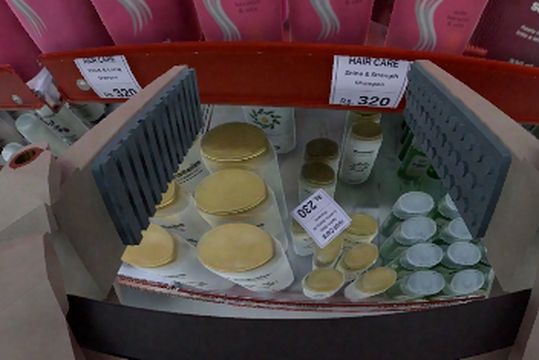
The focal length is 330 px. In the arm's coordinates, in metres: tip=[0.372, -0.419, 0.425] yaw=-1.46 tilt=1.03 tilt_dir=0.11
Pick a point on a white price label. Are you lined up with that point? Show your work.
White price label: pixel (326, 219)
Going straight down, the gripper lands at: (306, 266)
Offset right in the picture ≈ 0.021 m
Offset up in the picture ≈ 0.024 m
Picture right, in the arm's axes = (cos(yaw), sin(yaw)) = (cos(-1.46), sin(-1.46)) = (0.111, -0.994)
Picture up, in the arm's axes = (-sin(yaw), cos(yaw)) = (0.994, 0.111)
Move = offset right · picture right + offset up · picture up = 0.021 · (0.111, -0.994) + 0.024 · (0.994, 0.111) = (0.026, -0.018) m
Goal = tip + move = (0.372, -0.419) + (0.026, -0.018) = (0.398, -0.437) m
Distance to move = √(0.026² + (-0.018)²) = 0.032 m
Lined up (within 0.02 m)? 0.032 ≥ 0.02, so no
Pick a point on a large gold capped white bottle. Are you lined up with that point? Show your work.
Large gold capped white bottle: pixel (233, 195)
Going straight down, the gripper lands at: (306, 266)
Offset right in the picture ≈ -0.054 m
Offset up in the picture ≈ 0.021 m
Picture right, in the arm's axes = (cos(yaw), sin(yaw)) = (cos(-1.46), sin(-1.46)) = (0.111, -0.994)
Picture up, in the arm's axes = (-sin(yaw), cos(yaw)) = (0.994, 0.111)
Move = offset right · picture right + offset up · picture up = -0.054 · (0.111, -0.994) + 0.021 · (0.994, 0.111) = (0.015, 0.056) m
Goal = tip + move = (0.372, -0.419) + (0.015, 0.056) = (0.387, -0.363) m
Distance to move = √(0.015² + 0.056²) = 0.058 m
Lined up (within 0.02 m)? 0.058 ≥ 0.02, so no
